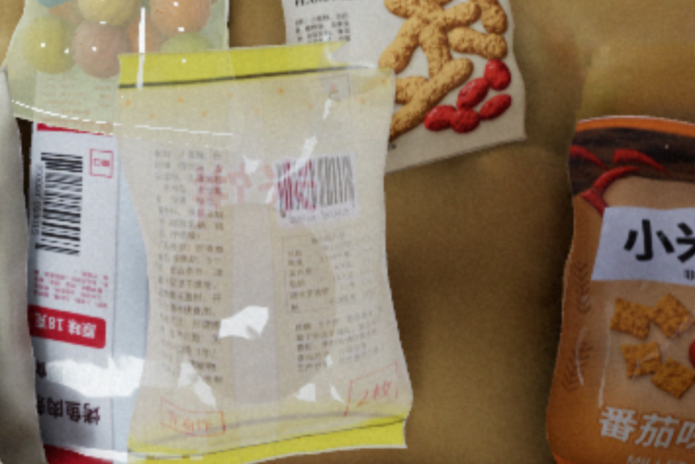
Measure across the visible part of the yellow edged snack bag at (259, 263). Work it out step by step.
True size ~ 12.4 cm
Edges: (247, 47), (270, 459)
Size in the image = sqrt((270 - 247)**2 + (459 - 47)**2) = 413 px
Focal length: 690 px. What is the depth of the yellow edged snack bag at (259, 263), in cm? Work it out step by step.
Depth = focal length * true size / size in the image = 690 * 12.4 / 413 = 20.7 cm
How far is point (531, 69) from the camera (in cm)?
22.7
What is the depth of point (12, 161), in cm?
21.7
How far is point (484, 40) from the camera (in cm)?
20.6
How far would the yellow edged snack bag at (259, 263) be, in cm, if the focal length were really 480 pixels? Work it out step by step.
Depth = focal length * true size / size in the image = 480 * 12.4 / 413 = 14.4 cm
